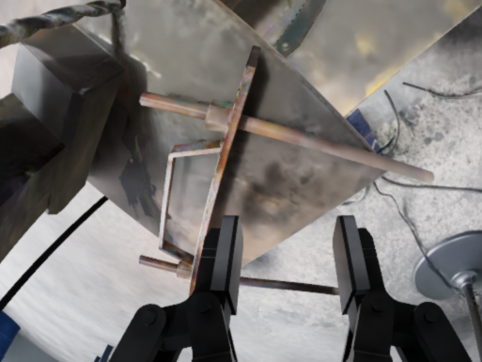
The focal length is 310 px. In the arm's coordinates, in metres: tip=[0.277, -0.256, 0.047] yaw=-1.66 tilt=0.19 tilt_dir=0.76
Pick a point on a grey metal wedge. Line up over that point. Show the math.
Grey metal wedge: pixel (289, 42)
Where the gripper would land: (308, 118)
Error right in the image ≈ -0.034 m
Error up in the image ≈ 0.031 m
Image right, in the arm's axes = (cos(yaw), sin(yaw)) = (cos(-1.66), sin(-1.66)) = (-0.089, -0.996)
Image up, in the arm's axes = (-sin(yaw), cos(yaw)) = (0.996, -0.089)
Move = error right · image right + error up · image up = -0.034 · (-0.089, -0.996) + 0.031 · (0.996, -0.089) = (0.034, 0.031) m
New position = tip + move = (0.277, -0.256) + (0.034, 0.031) = (0.311, -0.225) m
Length of the move = √(0.034² + 0.031²) = 0.046 m
Lined up before moving (within 0.02 m)? 0.046 ≥ 0.02, so no
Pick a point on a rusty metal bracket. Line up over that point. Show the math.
Rusty metal bracket: pixel (215, 117)
Where the gripper would land: (308, 118)
Error right in the image ≈ -0.061 m
Error up in the image ≈ 0.015 m
Image right, in the arm's axes = (cos(yaw), sin(yaw)) = (cos(-1.66), sin(-1.66)) = (-0.089, -0.996)
Image up, in the arm's axes = (-sin(yaw), cos(yaw)) = (0.996, -0.089)
Move = error right · image right + error up · image up = -0.061 · (-0.089, -0.996) + 0.015 · (0.996, -0.089) = (0.020, 0.059) m
New position = tip + move = (0.277, -0.256) + (0.020, 0.059) = (0.297, -0.197) m
Length of the move = √(0.020² + 0.059²) = 0.062 m
Lined up before moving (within 0.02 m)? 0.062 ≥ 0.02, so no
